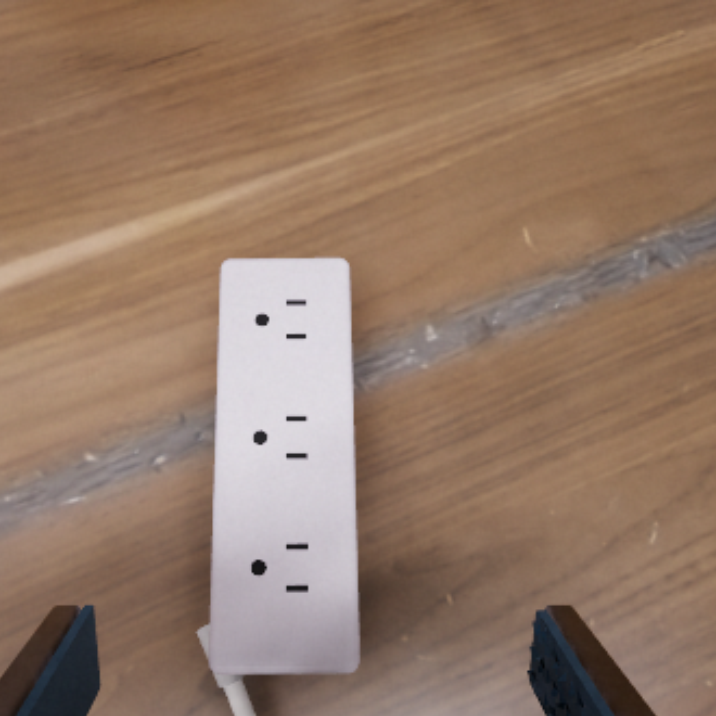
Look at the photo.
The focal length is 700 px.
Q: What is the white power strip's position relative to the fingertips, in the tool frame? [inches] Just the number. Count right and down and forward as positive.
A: [0.0, -0.2, 3.0]
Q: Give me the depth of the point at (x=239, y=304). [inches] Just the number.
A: 9.7
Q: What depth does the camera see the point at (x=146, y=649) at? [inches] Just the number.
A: 10.1
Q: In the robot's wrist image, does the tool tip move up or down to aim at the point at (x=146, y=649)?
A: down
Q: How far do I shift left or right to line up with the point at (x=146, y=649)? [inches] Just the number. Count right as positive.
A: -2.4
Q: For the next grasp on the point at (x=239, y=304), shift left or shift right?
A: left
